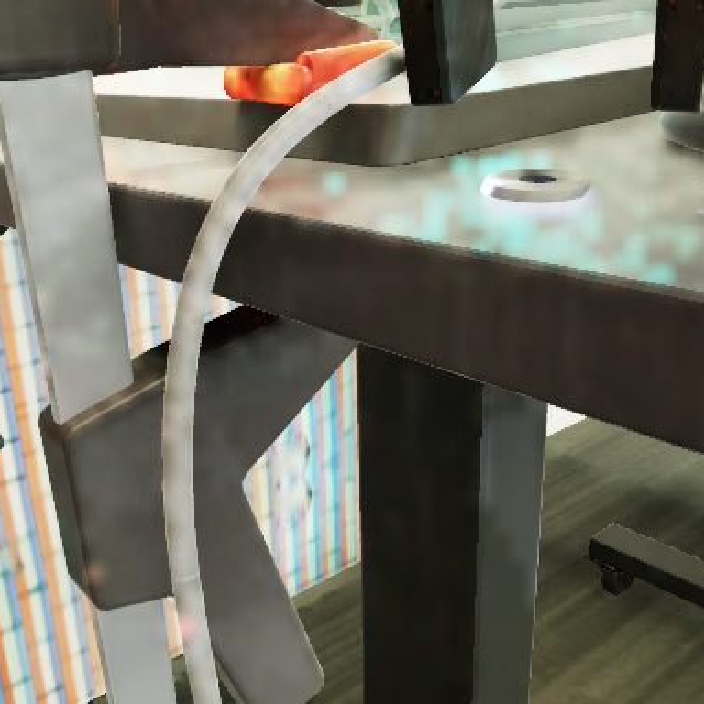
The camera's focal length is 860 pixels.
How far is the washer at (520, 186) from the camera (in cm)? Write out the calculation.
Physical size ≈ 1.7 cm
Opposite edges: (482, 186), (589, 186)
Size in pixels = 589 − 482 = 107 px
Distance = focal length × physical size ÷ size in pixels = 860 × 1.7 ÷ 107 = 13.7 cm
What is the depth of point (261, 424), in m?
0.219
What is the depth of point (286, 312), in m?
0.150
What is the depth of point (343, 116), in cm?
18.6
